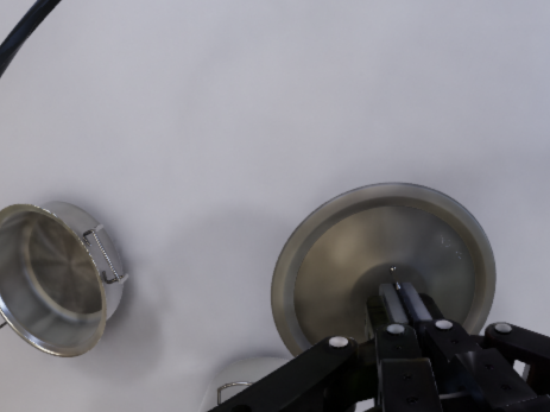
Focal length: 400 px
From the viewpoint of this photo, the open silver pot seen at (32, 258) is 247 mm away.
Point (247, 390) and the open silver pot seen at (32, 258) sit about 229 mm from each other.
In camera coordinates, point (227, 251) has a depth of 230 mm.
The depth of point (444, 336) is 106 mm.
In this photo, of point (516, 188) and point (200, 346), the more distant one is point (200, 346).
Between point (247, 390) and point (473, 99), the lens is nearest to point (247, 390).
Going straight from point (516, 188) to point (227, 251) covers 174 mm.
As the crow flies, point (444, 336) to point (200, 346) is 181 mm.
